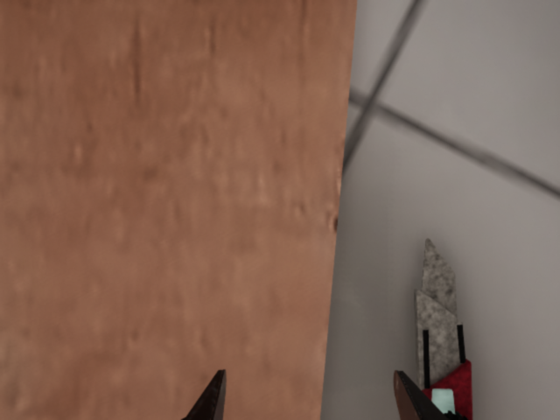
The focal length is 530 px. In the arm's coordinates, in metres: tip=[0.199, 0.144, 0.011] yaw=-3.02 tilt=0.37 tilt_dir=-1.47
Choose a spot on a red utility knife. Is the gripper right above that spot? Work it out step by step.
Red utility knife: pixel (436, 360)
Where the gripper would land: (299, 330)
Gap right in the picture ≈ 0.058 m
Gap up in the picture ≈ -0.012 m
Picture right, in the arm's axes = (cos(yaw), sin(yaw)) = (cos(-3.02), sin(-3.02)) = (-0.993, -0.121)
Picture up, in the arm's axes = (-sin(yaw), cos(yaw)) = (0.121, -0.993)
Move = gap right * picture right + gap up * picture up = 0.058 * (-0.993, -0.121) + (-0.012) * (0.121, -0.993) = (-0.059, 0.005) m
Target = tip + move = (0.199, 0.144) + (-0.059, 0.005) = (0.140, 0.149) m
Length of the move = sqrt((-0.059)^2 + 0.005^2) = 0.059 m
Lined up (within 0.02 m)? 0.059 >= 0.02, so no
